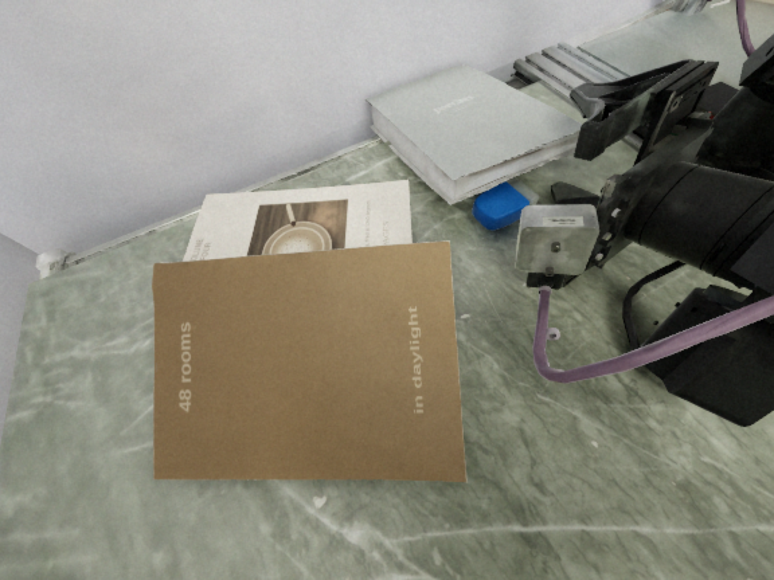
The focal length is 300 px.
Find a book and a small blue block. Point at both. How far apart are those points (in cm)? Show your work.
Book: at (260, 392), depth ≈ 20.7 cm
Small blue block: at (503, 212), depth ≈ 30.0 cm
Difference in the image plane ≈ 25.2 cm
Depth difference = 30.0 - 20.7 = 9.3 cm
Straight-line distance = √(difference in the image plane² + depth difference²) = √(25.2² + 9.3²) = 26.9 cm
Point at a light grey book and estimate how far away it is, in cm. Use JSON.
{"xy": [434, 124], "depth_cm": 34.1}
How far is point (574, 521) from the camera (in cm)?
20.3
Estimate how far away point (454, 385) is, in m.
0.193
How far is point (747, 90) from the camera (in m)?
0.272
